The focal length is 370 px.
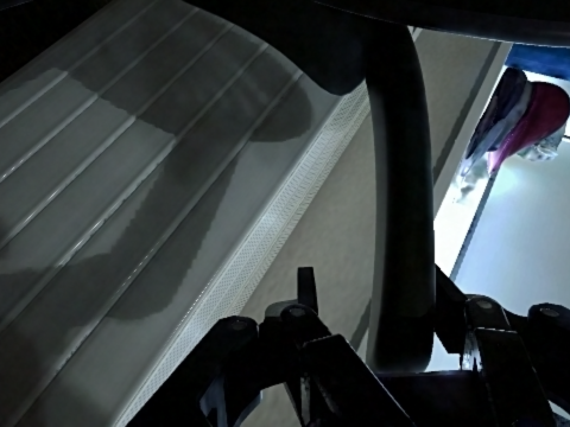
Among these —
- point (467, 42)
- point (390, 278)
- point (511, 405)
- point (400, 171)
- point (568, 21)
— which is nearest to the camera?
point (511, 405)

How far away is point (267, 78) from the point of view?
1.653ft

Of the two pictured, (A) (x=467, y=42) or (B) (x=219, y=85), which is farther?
(A) (x=467, y=42)

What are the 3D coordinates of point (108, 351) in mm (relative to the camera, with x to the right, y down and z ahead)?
(-154, 122, 342)

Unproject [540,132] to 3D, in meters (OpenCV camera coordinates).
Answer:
(0.574, -0.182, 0.787)

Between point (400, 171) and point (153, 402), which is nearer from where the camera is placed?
point (153, 402)

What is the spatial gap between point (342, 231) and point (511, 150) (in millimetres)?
544

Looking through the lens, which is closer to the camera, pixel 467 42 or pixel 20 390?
pixel 20 390

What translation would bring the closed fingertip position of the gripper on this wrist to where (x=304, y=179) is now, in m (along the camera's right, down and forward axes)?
(-0.011, -0.075, 0.308)

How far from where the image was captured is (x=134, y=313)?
0.357 m

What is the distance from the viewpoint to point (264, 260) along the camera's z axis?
46.9 cm

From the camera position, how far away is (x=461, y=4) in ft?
0.649

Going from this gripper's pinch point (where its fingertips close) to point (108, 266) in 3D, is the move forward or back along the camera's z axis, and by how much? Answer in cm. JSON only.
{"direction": "forward", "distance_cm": 21.7}

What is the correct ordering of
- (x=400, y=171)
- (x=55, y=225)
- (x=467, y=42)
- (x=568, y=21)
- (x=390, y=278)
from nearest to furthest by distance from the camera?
1. (x=390, y=278)
2. (x=400, y=171)
3. (x=568, y=21)
4. (x=55, y=225)
5. (x=467, y=42)

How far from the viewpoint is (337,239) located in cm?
51.6

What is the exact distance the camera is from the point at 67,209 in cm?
42.8

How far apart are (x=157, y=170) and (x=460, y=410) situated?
16.47 inches

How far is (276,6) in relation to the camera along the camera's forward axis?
0.249m

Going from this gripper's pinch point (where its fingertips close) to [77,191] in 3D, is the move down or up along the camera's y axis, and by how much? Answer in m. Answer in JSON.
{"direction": "up", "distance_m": 0.056}

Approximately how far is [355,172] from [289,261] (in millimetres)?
177

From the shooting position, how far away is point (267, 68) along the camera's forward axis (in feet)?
1.689

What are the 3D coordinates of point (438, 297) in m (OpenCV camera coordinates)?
(0.060, 0.033, 0.140)

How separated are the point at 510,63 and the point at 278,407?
2.840 feet

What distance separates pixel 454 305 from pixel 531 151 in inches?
36.86

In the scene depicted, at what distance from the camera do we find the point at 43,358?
13.61 inches

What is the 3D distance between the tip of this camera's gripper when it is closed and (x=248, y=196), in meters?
0.259

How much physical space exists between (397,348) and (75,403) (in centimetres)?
31.3
